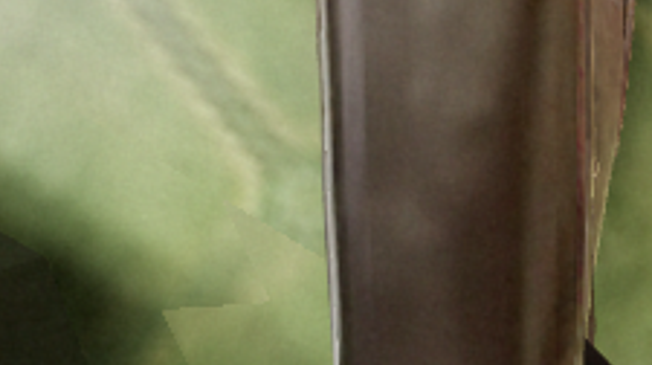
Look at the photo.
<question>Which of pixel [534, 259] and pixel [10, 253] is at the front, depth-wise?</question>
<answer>It looks like pixel [534, 259] is nearer.</answer>
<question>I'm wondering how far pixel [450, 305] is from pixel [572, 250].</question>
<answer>Around 14 millimetres.</answer>
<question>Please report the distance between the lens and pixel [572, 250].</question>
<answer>It's roughly 43 millimetres from the lens.</answer>
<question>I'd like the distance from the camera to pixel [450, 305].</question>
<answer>Somewhere near 47 millimetres.</answer>
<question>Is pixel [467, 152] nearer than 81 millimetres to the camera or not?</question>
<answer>Yep</answer>
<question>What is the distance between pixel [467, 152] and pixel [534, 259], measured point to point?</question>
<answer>I get 13 millimetres.</answer>
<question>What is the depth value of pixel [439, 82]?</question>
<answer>Somewhere near 45 millimetres.</answer>
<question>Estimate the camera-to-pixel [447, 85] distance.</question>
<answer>That's 45 millimetres.</answer>
